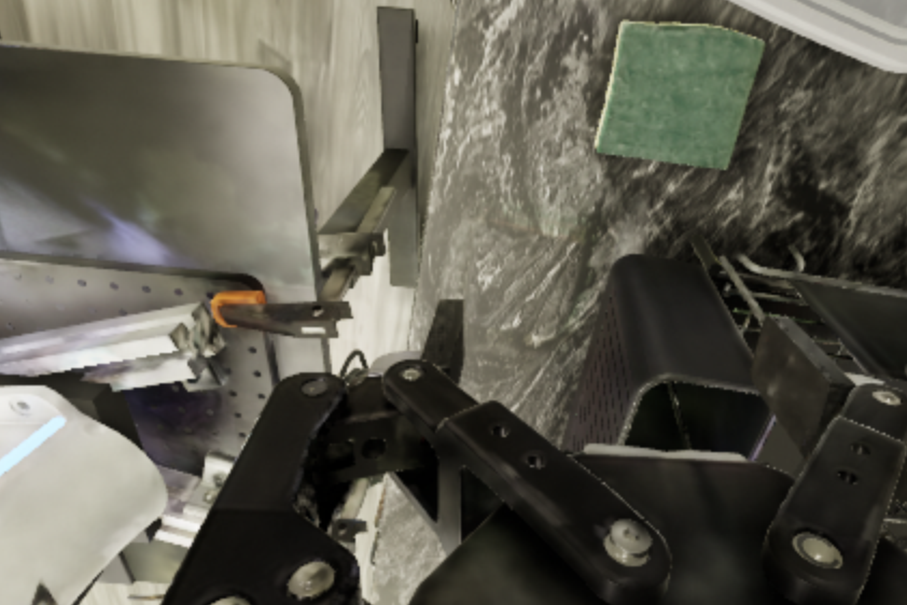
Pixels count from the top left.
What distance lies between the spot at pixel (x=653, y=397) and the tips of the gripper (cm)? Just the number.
18.9
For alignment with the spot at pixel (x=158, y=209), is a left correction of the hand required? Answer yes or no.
Yes
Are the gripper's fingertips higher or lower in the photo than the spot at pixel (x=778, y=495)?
Higher
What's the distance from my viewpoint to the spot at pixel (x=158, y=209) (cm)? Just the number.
40.7
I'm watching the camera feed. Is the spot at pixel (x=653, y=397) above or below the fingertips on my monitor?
Below
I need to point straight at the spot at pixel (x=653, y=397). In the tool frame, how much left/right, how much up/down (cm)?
right: 5.7, down: 12.2
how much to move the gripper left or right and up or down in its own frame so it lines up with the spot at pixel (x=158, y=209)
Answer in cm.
left: 30.0, down: 3.2
